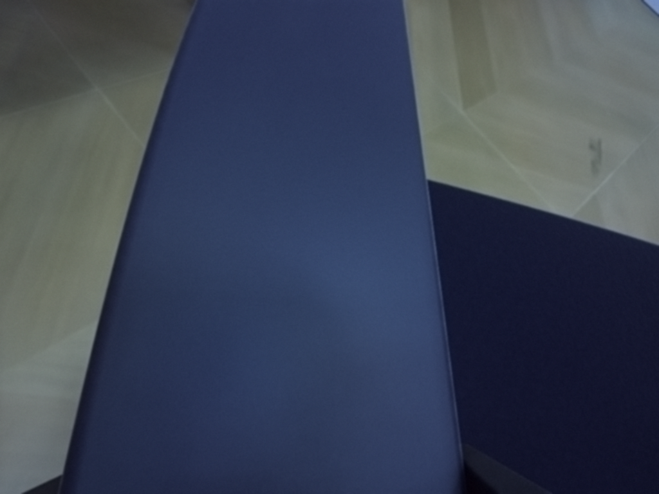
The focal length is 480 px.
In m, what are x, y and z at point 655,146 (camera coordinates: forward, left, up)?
(1.611, -1.100, 0.338)

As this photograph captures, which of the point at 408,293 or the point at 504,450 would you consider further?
the point at 504,450

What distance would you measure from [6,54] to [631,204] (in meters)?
1.583

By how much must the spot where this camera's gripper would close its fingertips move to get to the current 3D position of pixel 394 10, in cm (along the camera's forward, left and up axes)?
(5.6, -3.1, 13.2)

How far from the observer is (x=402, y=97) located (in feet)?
0.470

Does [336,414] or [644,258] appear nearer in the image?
[336,414]

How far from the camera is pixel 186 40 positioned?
123mm

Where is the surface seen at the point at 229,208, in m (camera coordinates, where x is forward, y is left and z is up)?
(0.103, 0.022, 0.008)

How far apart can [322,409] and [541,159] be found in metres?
1.409

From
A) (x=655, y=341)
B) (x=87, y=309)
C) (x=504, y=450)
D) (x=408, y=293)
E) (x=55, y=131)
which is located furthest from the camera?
(x=55, y=131)

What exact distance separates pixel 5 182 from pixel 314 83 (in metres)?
0.823

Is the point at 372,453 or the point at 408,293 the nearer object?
the point at 372,453

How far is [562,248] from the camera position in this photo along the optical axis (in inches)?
17.11

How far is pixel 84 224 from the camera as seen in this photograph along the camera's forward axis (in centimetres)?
78.4

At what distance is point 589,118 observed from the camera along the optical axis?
154.1 centimetres

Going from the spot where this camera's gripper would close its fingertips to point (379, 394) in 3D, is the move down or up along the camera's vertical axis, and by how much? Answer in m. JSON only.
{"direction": "up", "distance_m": 0.021}

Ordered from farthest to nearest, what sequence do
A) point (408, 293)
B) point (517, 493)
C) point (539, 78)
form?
point (539, 78)
point (408, 293)
point (517, 493)

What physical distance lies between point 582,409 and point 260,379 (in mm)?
347

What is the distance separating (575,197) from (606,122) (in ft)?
1.442

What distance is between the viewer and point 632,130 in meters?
1.605

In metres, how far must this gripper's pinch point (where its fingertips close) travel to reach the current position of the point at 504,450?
0.256

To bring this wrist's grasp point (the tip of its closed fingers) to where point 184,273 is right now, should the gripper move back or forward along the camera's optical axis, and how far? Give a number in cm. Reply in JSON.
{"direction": "back", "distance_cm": 1.7}

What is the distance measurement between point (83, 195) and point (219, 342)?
0.827 metres

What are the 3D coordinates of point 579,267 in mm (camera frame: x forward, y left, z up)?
(430, -225, -19)

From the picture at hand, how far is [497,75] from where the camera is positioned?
4.790ft

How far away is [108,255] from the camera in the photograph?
0.775 metres

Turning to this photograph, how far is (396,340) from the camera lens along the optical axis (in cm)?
10.3
